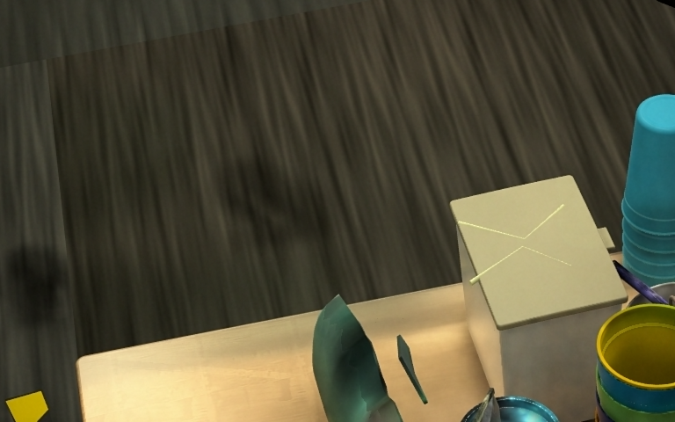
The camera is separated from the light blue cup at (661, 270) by one hundred eighty-four centimetres.
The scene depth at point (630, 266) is one hundred eighty-six centimetres.
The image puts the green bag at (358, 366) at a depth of one hundred sixty-one centimetres.
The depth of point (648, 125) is one hundred seventy-five centimetres.
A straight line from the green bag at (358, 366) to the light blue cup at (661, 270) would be thirty-seven centimetres long.
